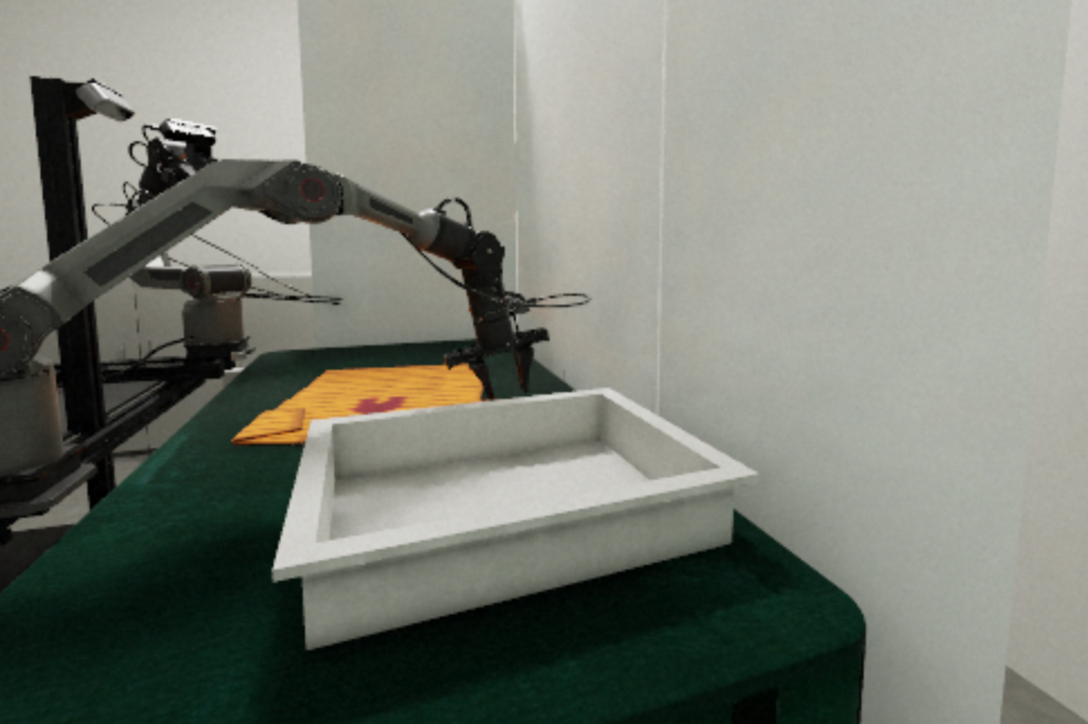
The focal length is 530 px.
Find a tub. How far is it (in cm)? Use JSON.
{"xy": [499, 480], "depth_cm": 58.5}
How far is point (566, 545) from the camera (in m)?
0.409
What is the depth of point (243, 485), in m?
0.584
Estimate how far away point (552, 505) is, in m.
0.399
